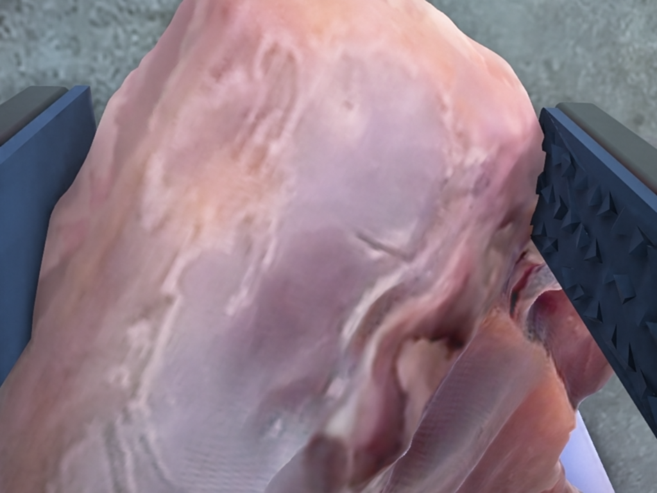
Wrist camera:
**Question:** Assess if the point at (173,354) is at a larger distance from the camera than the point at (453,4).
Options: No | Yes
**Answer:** No

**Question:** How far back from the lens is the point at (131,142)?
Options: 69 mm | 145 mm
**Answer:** 69 mm

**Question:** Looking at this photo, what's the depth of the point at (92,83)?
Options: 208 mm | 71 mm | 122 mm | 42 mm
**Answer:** 122 mm

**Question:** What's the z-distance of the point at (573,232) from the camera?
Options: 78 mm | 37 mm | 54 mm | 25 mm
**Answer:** 78 mm

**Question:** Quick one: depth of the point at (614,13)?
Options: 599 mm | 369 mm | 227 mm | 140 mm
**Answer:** 140 mm

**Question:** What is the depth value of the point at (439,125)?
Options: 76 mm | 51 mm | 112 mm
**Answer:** 76 mm

